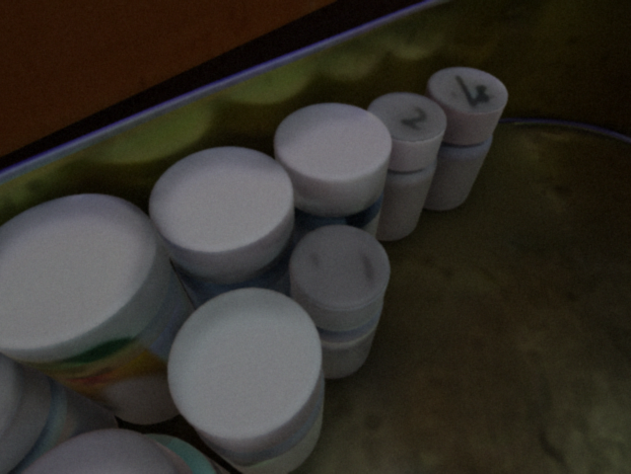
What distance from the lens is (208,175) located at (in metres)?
0.096

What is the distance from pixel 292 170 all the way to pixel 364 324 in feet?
0.137

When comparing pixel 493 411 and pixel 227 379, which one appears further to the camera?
pixel 493 411

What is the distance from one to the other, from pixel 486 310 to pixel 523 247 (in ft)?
0.112

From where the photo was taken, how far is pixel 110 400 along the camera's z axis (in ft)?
0.302

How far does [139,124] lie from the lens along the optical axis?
3.42 inches

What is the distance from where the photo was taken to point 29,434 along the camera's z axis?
0.075 m

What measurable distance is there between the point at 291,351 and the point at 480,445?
0.074m

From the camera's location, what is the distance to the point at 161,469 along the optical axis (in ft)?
0.191

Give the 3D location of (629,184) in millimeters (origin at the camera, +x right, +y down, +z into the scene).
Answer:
(139, -23, 173)

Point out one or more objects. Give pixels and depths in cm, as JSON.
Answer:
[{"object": "standing bottle", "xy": [82, 321], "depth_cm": 6.7}]

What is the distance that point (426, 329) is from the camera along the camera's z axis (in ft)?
0.432

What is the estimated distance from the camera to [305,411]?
72 millimetres

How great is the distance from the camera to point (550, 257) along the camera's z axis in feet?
0.490

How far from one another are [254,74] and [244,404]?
0.075m

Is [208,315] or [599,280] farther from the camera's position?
[599,280]

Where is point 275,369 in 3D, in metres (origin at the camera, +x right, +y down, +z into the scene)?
(-0.007, 0.024, 0.071)

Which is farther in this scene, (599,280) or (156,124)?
(599,280)
